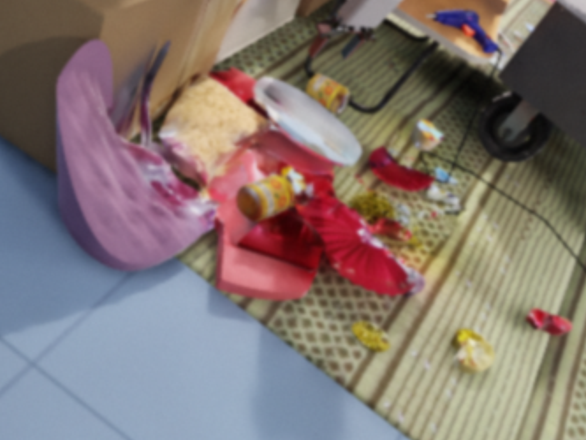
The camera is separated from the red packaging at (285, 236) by 118.6 centimeters.
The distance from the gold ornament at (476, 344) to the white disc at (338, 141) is 52.2 centimeters.
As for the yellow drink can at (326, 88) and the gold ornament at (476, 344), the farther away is the yellow drink can.
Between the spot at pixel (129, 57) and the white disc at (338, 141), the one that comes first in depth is the spot at pixel (129, 57).
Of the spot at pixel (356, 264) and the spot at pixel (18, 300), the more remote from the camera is the spot at pixel (356, 264).
